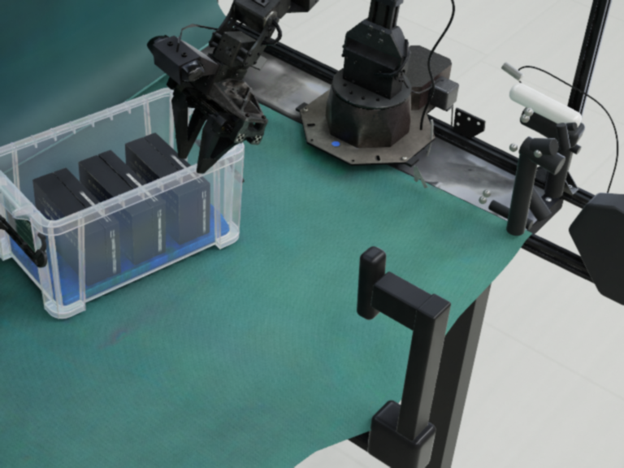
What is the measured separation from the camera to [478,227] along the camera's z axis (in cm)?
179.7

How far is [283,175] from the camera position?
187.9cm

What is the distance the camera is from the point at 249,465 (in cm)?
145.5

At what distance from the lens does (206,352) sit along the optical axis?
5.214ft

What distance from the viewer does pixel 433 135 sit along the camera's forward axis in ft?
6.326

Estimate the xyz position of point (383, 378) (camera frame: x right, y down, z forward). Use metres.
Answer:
(0.092, 0.186, 1.575)

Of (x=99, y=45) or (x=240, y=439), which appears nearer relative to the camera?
(x=240, y=439)

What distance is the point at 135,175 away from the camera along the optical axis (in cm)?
167.7

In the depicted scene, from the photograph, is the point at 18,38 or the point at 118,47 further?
the point at 118,47

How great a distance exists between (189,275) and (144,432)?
0.285 meters

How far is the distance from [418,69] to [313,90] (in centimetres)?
18.9

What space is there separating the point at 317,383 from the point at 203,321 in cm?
18.3

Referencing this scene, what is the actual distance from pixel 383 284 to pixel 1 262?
1.978 feet

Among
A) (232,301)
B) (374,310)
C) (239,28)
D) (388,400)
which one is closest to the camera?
(374,310)

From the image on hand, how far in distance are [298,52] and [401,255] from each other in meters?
0.516

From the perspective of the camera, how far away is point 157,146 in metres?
1.731

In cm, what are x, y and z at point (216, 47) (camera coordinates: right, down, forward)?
(-11.9, -23.2, 152.0)

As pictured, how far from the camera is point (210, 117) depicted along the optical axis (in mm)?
1533

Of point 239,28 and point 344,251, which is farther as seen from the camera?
point 239,28

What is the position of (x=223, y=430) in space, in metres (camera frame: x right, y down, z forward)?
(-0.108, 0.240, 1.493)

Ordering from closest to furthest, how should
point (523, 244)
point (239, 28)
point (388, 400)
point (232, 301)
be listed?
point (388, 400) < point (232, 301) < point (523, 244) < point (239, 28)

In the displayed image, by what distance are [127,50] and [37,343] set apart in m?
0.617

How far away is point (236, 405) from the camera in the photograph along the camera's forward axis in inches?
59.99
